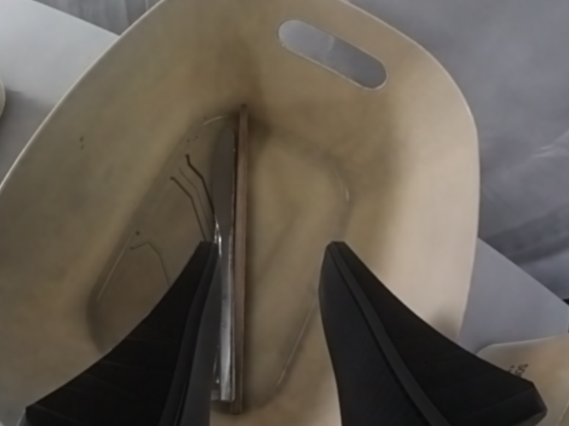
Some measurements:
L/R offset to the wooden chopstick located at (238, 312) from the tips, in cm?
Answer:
Close to 1.2 cm left.
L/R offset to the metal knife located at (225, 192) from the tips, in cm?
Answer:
Close to 2.2 cm left.
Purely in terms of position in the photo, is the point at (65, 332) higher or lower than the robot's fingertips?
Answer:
In the photo, the point at (65, 332) appears lower than the robot's fingertips.
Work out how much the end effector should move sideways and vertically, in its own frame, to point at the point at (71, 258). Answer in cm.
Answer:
You'd move 10.1 cm left and 4.1 cm down.
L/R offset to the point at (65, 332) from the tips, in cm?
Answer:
Close to 10.9 cm left.
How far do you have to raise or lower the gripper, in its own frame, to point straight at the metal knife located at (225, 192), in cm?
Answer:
The gripper should go 5.1 cm down.
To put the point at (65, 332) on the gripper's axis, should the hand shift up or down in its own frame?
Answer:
It's down.
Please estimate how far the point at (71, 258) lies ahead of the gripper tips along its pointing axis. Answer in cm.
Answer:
Approx. 4.7 cm.
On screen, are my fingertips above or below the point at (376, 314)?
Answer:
The fingertips appear above the point at (376, 314) in the 2D image.
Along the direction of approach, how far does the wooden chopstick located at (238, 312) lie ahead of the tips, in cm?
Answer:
7.4 cm or so.
